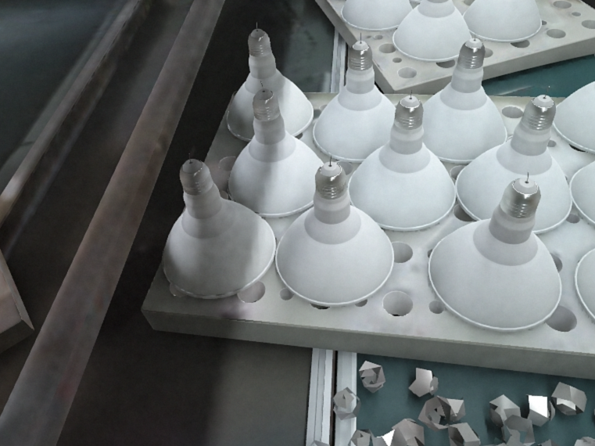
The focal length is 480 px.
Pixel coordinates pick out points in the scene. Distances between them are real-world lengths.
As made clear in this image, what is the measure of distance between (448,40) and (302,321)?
0.489 m

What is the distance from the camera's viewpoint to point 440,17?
0.694 m

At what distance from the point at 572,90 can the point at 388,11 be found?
0.300 meters

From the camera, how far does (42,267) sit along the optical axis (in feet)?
1.909

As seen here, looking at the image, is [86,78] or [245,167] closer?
[245,167]

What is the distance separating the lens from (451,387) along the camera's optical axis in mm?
442

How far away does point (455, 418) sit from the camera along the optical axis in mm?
408

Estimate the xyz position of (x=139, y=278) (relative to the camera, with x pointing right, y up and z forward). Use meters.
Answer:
(-0.183, -0.064, 0.558)

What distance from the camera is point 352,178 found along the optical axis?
0.549 metres

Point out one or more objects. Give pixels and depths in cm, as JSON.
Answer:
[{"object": "white light bulb", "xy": [439, 23], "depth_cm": 69.5}, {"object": "tray bulb", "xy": [263, 183], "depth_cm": 52.1}, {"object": "white holed tray", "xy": [573, 335], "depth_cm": 41.2}]

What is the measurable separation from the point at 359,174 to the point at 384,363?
0.200m

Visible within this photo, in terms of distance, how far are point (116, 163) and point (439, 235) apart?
18.23 inches

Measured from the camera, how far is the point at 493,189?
1.598ft

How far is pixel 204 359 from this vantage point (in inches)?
19.12

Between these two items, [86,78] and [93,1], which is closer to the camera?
[86,78]

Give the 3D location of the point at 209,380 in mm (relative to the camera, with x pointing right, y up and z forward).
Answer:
(-86, -154, 471)

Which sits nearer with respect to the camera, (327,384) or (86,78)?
(327,384)

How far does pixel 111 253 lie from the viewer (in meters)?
0.467
